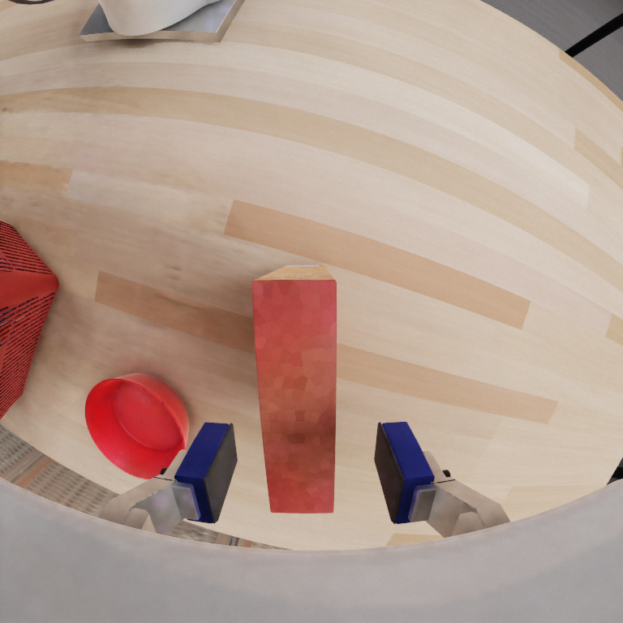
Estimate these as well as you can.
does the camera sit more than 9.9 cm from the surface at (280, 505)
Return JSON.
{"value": true}
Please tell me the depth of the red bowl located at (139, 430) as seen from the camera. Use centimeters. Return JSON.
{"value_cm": 31.4}
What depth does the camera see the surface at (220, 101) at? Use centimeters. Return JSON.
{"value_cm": 25.6}
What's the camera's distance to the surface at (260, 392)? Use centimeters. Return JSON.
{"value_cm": 13.5}
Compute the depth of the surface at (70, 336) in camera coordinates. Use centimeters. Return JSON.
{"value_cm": 29.7}
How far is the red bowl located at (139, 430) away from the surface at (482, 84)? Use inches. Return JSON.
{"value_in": 21.3}
